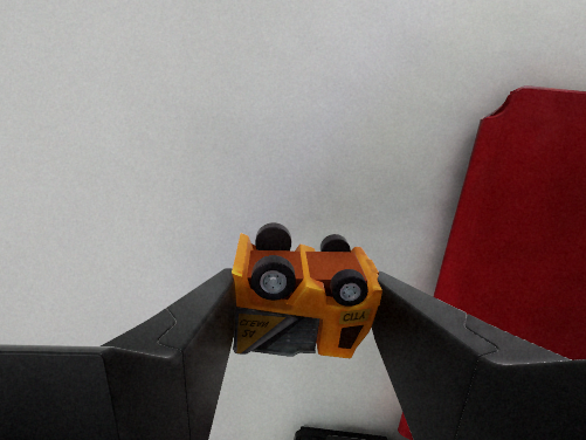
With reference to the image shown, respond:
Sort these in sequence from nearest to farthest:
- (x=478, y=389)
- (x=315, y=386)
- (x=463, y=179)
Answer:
(x=478, y=389)
(x=463, y=179)
(x=315, y=386)

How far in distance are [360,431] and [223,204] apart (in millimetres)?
182

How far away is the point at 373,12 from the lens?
0.496 feet

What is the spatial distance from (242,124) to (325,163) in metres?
0.044

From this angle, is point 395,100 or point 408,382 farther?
point 395,100

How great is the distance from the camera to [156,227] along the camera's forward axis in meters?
0.177

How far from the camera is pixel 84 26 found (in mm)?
144

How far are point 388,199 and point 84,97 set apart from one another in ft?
0.507

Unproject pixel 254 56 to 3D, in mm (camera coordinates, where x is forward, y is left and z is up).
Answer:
(153, 18, 72)

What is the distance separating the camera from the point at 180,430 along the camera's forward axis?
0.193 feet

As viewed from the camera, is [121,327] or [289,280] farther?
[121,327]

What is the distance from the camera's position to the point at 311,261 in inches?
4.29

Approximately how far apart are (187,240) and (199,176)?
36 millimetres

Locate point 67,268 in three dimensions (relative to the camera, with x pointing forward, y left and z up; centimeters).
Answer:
(18.2, 12.8, -2.7)

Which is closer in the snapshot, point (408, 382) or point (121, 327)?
point (408, 382)

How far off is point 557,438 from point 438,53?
0.153 meters

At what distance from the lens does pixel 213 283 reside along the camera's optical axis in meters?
0.091

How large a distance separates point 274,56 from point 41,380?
0.150 meters

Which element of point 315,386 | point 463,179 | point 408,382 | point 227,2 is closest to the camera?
point 408,382

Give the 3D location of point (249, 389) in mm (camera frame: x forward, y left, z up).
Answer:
(218, 29, -109)

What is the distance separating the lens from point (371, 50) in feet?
0.512

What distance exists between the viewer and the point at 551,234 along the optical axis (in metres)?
0.177

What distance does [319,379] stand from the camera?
218 millimetres
